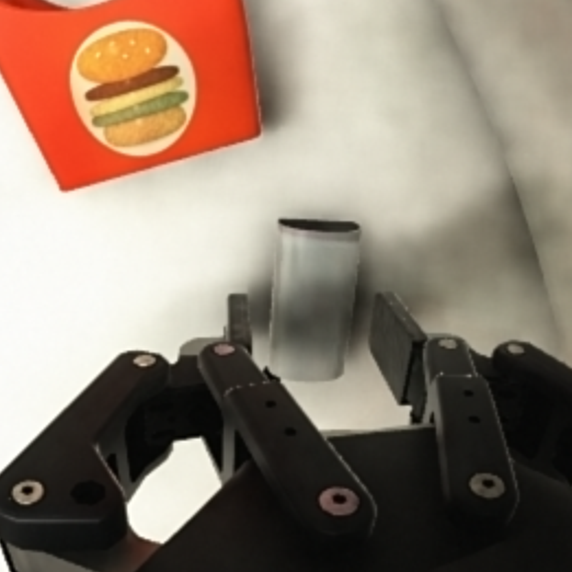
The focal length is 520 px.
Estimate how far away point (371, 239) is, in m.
0.172
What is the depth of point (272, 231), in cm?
17.1
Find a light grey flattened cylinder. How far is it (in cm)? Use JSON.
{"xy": [299, 332], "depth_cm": 16.4}
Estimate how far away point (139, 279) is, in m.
0.176
